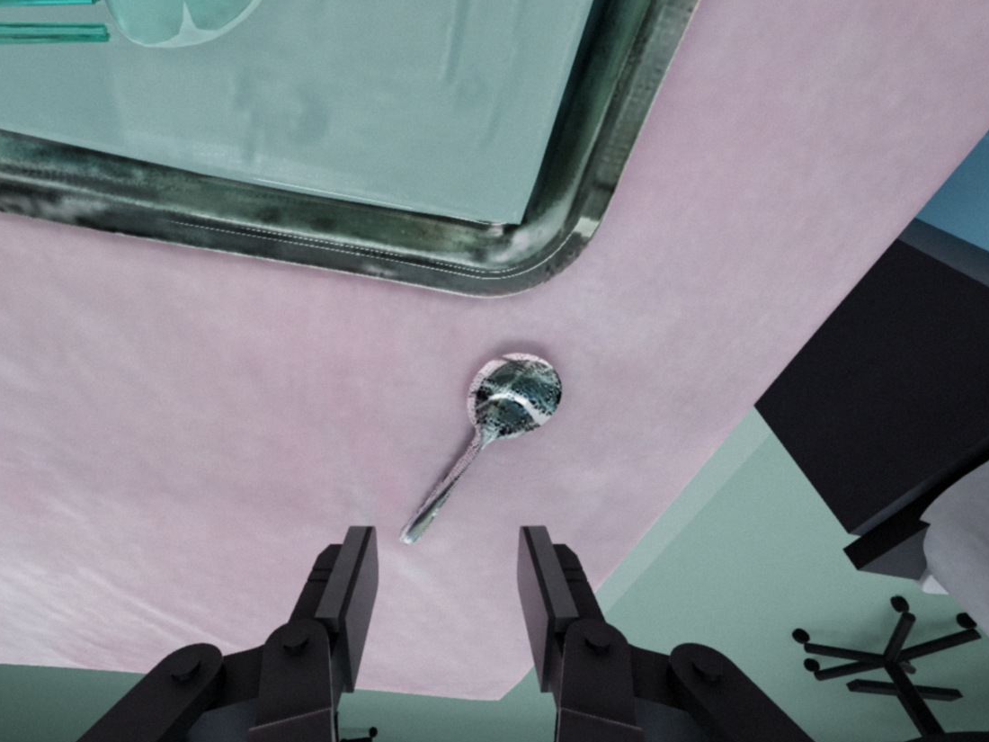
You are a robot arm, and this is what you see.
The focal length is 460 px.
Looking at the image, does the silver spoon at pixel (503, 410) sit to the right of the end effector? (yes/no)
yes
Does reaching the spot at pixel (971, 487) mean moving the hand left or right? Answer in a sentence.
The spot at pixel (971, 487) is positioned to the gripper's right.
what is distance of the spot at pixel (471, 259) to the camera
(in millimeters) Answer in a sentence.
The photo places the spot at pixel (471, 259) at a depth of 158 mm.
How far does the camera sit from the silver spoon in millimeters? Answer in a sentence.
From the lens, the silver spoon is about 220 mm away.
In the left-right direction, how far is the spot at pixel (471, 259) from the fingers in millimeters? Answer in a sentence.
With respect to the gripper tips, the lateral displacement of the spot at pixel (471, 259) is 8 mm to the right.
Report the horizontal and vertical correction that brings the gripper in line with the spot at pixel (935, 278). (in millimeters) Answer in a sentence.
To face the spot at pixel (935, 278) head-on, the hand should translate 283 mm to the right and 66 mm up.
